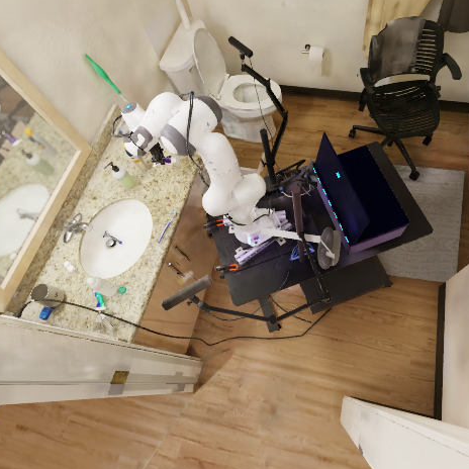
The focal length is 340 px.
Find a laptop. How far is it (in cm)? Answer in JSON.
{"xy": [374, 206], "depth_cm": 153.0}
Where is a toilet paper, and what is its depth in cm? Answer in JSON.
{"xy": [317, 53], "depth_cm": 247.8}
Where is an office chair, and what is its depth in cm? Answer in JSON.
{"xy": [402, 44], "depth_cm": 209.8}
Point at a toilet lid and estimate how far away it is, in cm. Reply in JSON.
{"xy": [206, 48], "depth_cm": 229.8}
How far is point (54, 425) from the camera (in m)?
2.07
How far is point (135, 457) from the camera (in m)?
1.96
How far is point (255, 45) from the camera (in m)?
2.65
